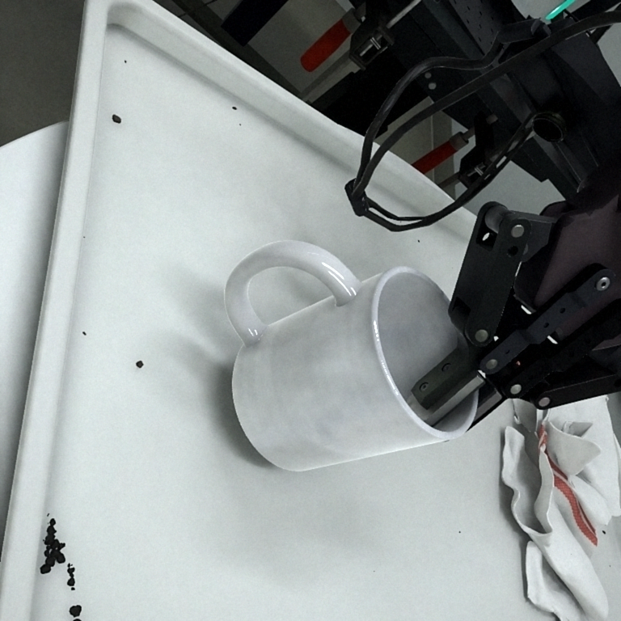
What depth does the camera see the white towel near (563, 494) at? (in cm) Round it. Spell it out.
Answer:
Fifty-four centimetres
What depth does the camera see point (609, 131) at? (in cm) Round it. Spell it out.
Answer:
Thirty centimetres
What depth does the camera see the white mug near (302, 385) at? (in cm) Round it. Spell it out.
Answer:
Twenty-six centimetres
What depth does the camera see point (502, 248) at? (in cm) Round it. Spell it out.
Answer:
Twenty-four centimetres
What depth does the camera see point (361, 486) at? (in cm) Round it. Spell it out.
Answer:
Thirty-eight centimetres
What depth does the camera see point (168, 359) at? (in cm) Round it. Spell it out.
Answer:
Thirty-one centimetres
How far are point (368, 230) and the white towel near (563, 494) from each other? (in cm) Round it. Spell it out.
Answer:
Thirty centimetres
